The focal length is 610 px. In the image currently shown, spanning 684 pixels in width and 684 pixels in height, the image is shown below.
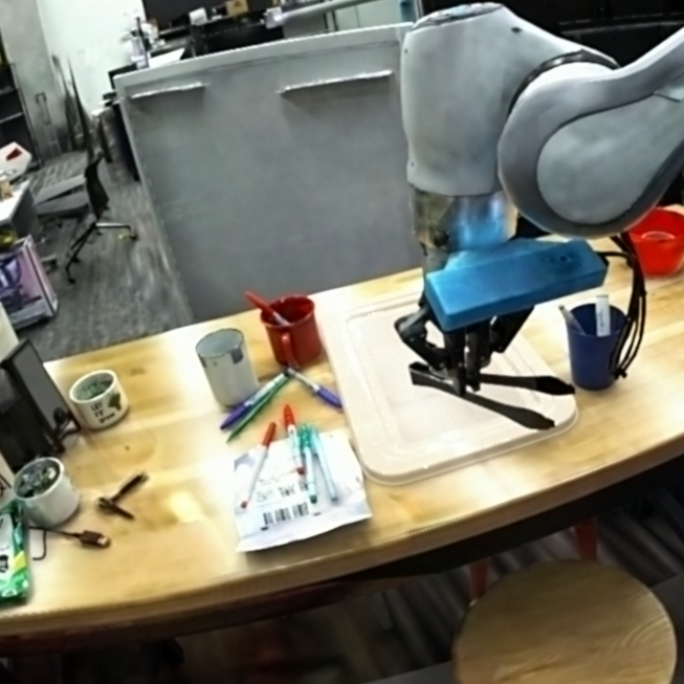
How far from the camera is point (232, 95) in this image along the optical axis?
76.29 inches

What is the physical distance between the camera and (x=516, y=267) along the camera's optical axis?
1.387ft

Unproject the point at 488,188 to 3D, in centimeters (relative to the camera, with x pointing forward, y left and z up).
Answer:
(42.0, -10.5, 11.1)

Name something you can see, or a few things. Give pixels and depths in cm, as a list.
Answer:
- wooden stool [533,661]: 76.3 cm
- white cup [229,369]: 84.0 cm
- speaker [4,396]: 72.9 cm

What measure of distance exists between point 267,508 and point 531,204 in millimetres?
500

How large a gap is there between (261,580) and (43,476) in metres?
0.326

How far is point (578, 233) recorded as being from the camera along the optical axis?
0.334m

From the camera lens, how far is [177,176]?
2240 millimetres

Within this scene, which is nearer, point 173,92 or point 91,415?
point 91,415

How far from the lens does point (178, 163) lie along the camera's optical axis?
2.203 meters

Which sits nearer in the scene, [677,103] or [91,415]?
[677,103]

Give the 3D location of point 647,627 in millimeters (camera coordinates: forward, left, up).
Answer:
(749, -431, -431)

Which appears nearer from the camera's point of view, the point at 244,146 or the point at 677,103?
the point at 677,103

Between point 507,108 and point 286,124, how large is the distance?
165.1cm

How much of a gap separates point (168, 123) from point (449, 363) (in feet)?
6.285

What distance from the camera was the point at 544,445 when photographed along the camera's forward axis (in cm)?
69.5

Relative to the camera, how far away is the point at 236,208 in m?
2.210

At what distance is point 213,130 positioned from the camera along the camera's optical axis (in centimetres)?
205.1
